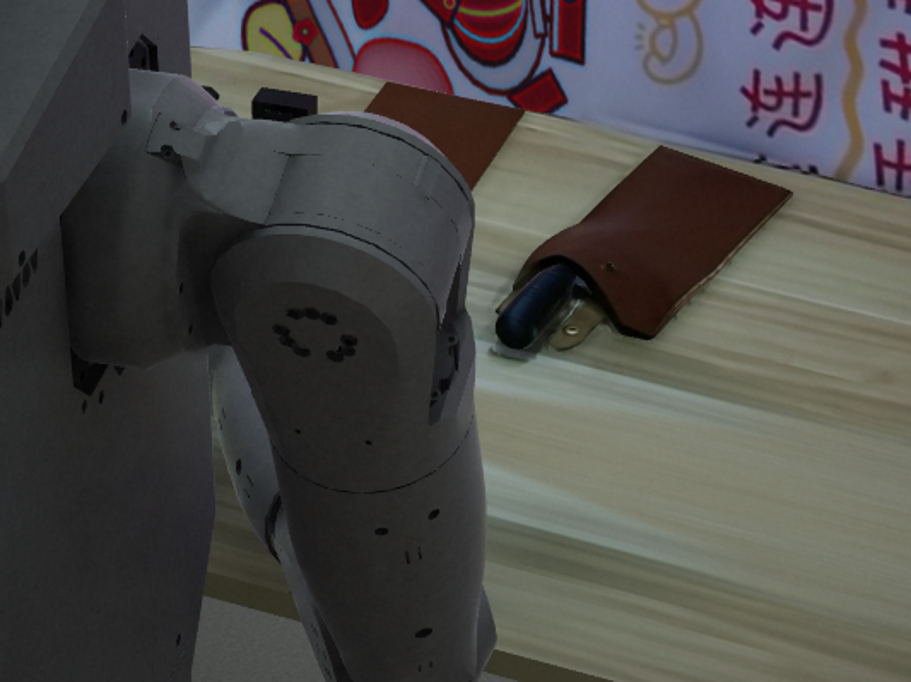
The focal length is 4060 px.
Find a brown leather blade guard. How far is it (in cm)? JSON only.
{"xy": [636, 250], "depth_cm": 297.5}
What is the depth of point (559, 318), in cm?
293.4
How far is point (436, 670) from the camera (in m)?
2.360
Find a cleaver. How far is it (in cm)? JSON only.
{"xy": [517, 330], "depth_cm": 289.2}
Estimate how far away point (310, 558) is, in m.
2.253
